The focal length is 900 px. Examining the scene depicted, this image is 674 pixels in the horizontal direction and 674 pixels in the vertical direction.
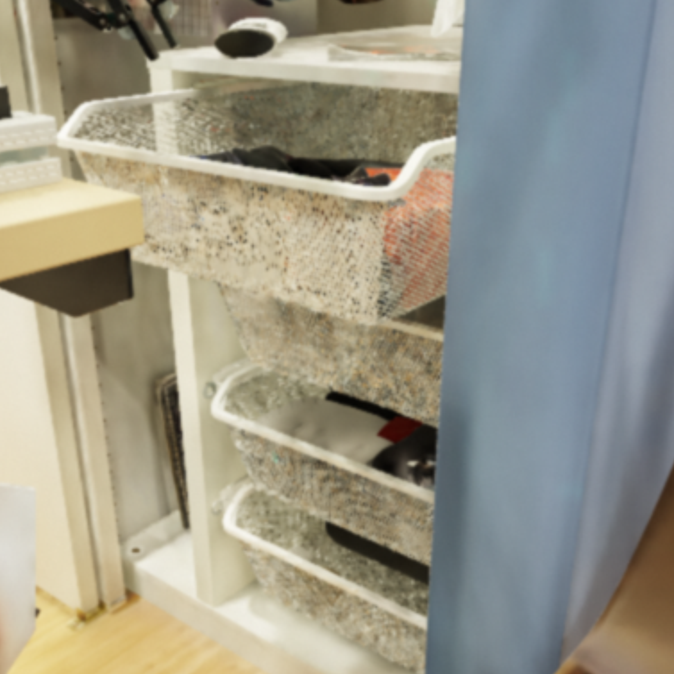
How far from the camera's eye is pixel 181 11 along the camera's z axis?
1152 millimetres

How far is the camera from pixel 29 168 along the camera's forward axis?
0.511 meters

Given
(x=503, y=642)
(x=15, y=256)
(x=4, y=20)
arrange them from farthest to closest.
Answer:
(x=4, y=20) → (x=503, y=642) → (x=15, y=256)

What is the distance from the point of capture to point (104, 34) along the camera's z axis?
1278 mm

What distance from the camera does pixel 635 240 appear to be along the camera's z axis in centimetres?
62.6

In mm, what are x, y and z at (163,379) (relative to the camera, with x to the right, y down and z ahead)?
(-290, 73, 1486)

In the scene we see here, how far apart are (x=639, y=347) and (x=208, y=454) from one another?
2.375ft

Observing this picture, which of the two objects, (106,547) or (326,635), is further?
(106,547)

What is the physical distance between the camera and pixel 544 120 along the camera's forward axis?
61.0 cm

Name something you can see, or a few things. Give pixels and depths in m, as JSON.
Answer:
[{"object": "white mesh basket drawer", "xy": [261, 433], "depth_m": 1.149}]

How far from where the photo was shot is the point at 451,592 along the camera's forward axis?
0.787 m

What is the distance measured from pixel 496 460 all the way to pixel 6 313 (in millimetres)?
830

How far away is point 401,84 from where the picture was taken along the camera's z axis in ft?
2.871

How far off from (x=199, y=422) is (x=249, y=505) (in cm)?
20.0

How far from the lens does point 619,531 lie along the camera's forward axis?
781 mm

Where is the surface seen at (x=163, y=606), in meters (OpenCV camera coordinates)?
(-0.286, 0.446, 1.443)

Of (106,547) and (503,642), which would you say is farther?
(106,547)

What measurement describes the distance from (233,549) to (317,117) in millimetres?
656
